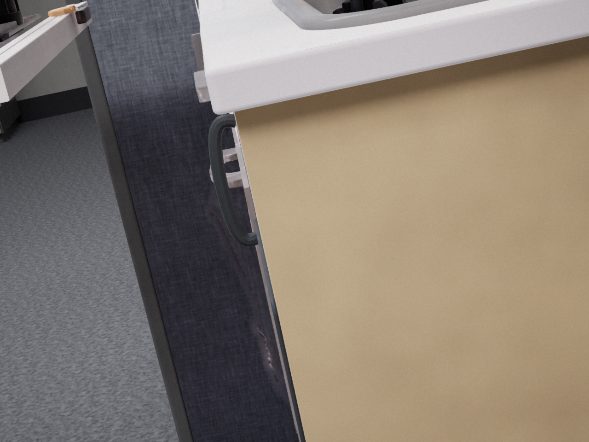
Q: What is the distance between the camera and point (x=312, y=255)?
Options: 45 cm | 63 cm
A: 45 cm
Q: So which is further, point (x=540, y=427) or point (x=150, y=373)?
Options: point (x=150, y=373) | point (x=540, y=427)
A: point (x=150, y=373)
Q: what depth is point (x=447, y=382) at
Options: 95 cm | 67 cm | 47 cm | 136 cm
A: 47 cm
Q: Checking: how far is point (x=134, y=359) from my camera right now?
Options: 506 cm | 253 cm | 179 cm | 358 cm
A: 179 cm
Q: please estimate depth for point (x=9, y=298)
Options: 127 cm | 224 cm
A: 224 cm
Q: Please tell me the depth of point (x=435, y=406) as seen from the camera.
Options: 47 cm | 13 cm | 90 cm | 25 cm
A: 47 cm
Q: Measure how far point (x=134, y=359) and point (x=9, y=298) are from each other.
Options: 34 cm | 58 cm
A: 58 cm
